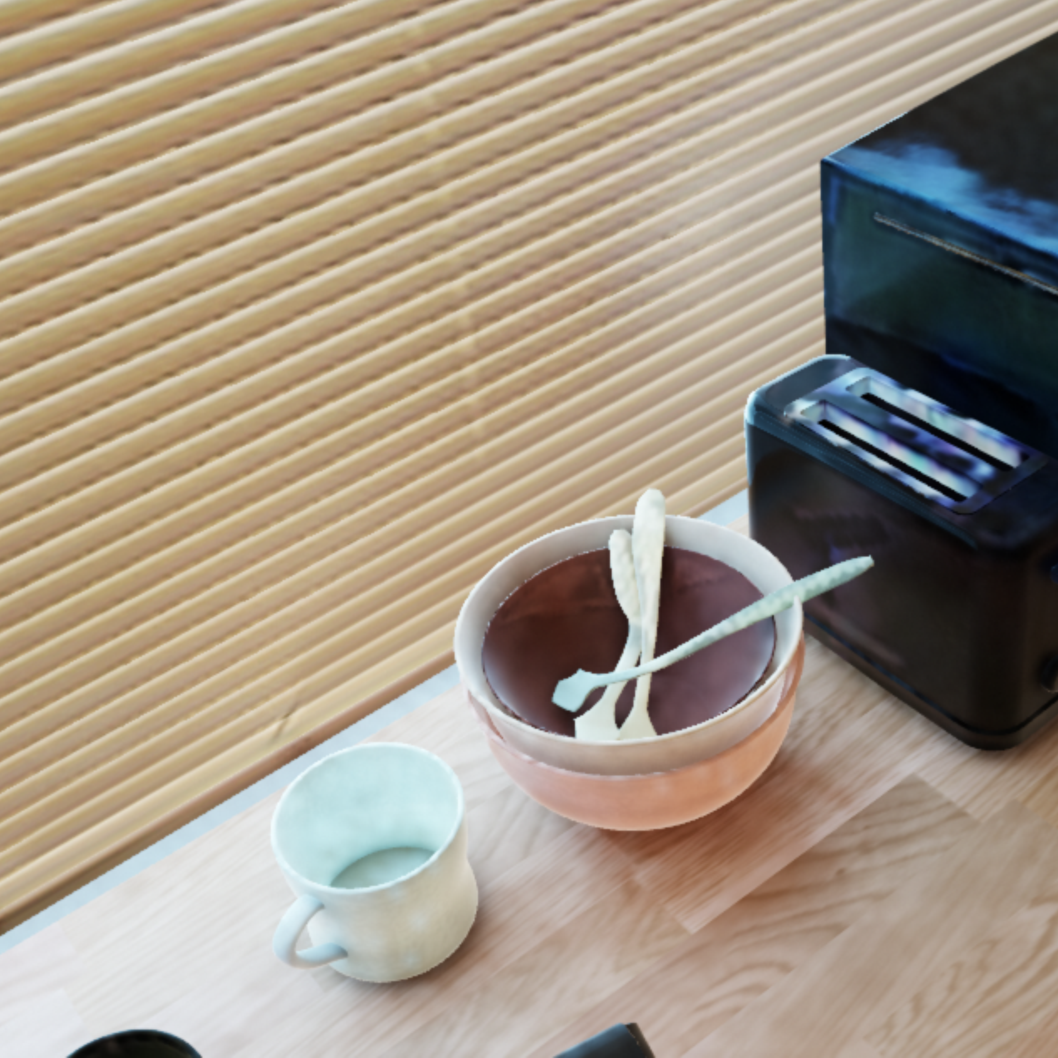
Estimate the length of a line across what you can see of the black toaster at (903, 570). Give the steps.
Physical size ≈ 16.8 cm
Edges: (855, 667), (978, 421)
Size in pixels = sqrt((978 - 855)^2 + (667 - 421)^2) = 275 px
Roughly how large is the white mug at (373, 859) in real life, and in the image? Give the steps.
Physical size ≈ 12.2 cm
Edges: (372, 743), (376, 980)
Size in pixels = sqrt((376 - 372)^2 + (980 - 743)^2) = 237 px
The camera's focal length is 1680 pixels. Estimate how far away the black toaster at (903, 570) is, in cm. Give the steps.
Distance = focal length * physical size / size in pixels = 1680 * 16.8 / 275 = 102.6 cm
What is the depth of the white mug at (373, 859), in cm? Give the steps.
Distance = focal length * physical size / size in pixels = 1680 * 12.2 / 237 = 86.5 cm
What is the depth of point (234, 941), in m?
0.919
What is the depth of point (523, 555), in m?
0.986
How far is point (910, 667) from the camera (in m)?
0.970
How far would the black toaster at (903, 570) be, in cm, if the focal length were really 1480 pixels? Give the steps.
Distance = focal length * physical size / size in pixels = 1480 * 16.8 / 275 = 90.4 cm
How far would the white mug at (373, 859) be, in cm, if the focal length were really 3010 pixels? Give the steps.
Distance = focal length * physical size / size in pixels = 3010 * 12.2 / 237 = 154.9 cm
